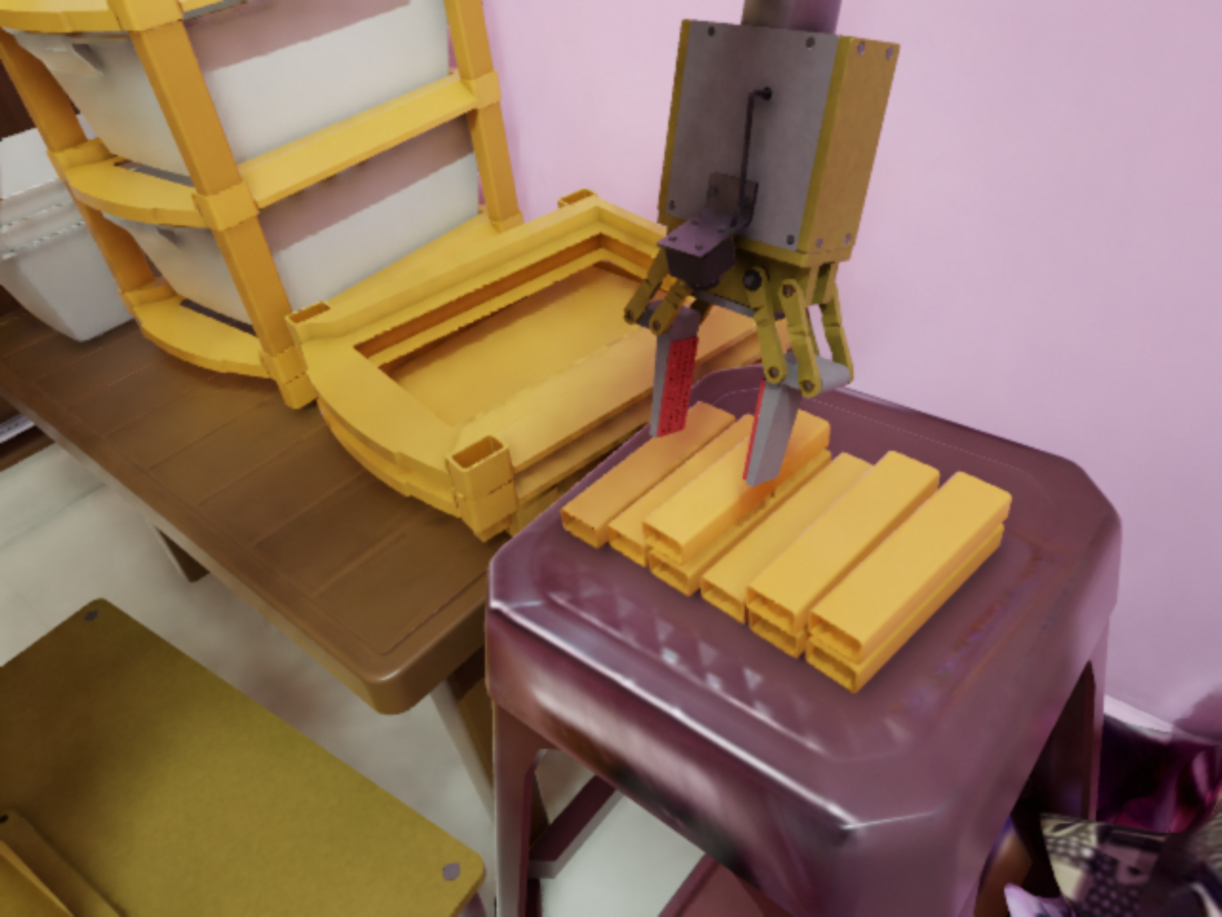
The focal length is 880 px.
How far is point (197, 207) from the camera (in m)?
0.683
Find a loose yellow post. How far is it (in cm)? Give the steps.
Pixel: (955, 528)
Edges: (886, 540), (935, 589)
Span in the image = √((935 - 886)² + (589 - 540)²) = 69 px
True span ≈ 3.4 cm
Distance from the camera = focal length × true span / span in the image = 880 × 3.4 / 69 = 43.4 cm
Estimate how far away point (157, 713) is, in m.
0.722
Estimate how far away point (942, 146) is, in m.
0.663
